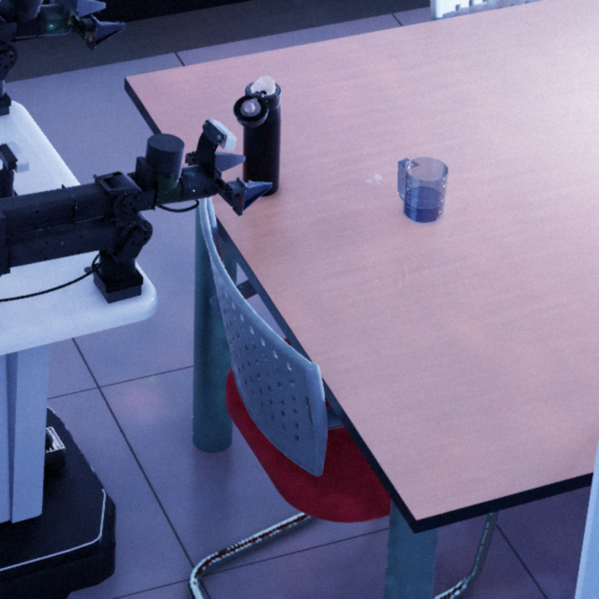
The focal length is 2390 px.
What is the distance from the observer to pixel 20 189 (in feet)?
13.911

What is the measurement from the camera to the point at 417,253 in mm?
4130

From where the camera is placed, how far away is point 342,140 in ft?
14.432

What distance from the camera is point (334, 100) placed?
450.6 centimetres

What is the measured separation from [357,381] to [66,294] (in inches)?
20.72

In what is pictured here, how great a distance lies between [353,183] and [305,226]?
0.159 metres

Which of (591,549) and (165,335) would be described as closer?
(591,549)

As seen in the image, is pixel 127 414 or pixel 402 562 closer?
pixel 402 562

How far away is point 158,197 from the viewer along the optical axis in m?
3.914

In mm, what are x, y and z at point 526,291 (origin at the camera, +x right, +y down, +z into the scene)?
(385, -14, 4054)

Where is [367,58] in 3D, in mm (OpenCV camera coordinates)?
(132, -467, 4631)

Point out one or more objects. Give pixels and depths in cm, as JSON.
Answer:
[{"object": "clear cup", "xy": [423, 209], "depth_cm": 417.2}, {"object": "black insulated cup", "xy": [268, 107], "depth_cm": 410.0}, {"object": "chair", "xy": [311, 473], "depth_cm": 399.0}]

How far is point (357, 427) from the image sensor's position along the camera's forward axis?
3756 millimetres

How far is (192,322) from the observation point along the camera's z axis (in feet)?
16.942

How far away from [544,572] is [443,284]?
794 millimetres

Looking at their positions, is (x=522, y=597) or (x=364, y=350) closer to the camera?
(x=364, y=350)

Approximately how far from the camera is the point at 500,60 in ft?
15.235

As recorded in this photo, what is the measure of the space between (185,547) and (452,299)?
889 mm
